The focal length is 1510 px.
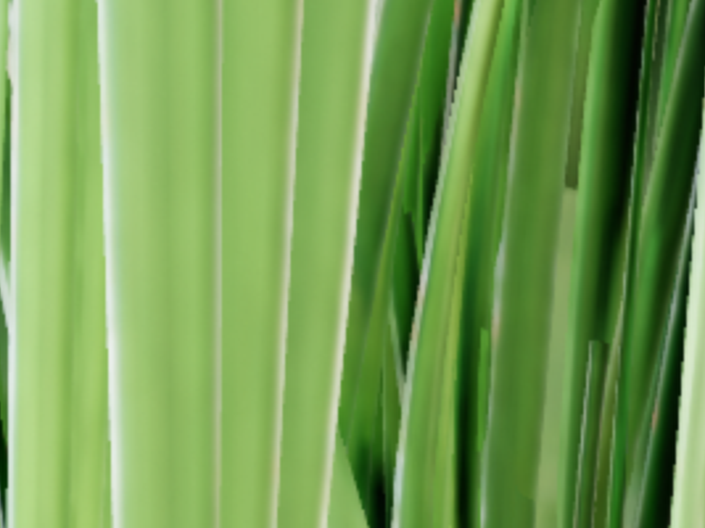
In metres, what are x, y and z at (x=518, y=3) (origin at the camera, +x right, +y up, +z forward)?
(0.013, 0.021, 0.123)

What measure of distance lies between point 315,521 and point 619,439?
53mm

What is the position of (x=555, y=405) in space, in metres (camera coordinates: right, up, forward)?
(0.018, -0.012, 0.135)

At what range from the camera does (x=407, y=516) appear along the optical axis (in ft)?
0.423

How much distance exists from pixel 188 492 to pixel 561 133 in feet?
0.182

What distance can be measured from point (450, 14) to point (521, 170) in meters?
0.014

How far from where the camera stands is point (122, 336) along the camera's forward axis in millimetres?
76

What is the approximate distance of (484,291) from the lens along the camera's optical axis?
129 mm

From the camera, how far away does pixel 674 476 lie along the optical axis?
12.9 cm

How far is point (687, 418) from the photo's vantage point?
122mm

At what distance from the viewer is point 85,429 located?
122 millimetres

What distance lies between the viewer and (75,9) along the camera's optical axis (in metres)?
0.112

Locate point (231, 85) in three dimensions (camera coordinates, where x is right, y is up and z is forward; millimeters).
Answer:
(-6, 9, 72)

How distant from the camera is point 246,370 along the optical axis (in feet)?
0.255

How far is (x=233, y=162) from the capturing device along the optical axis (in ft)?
0.241
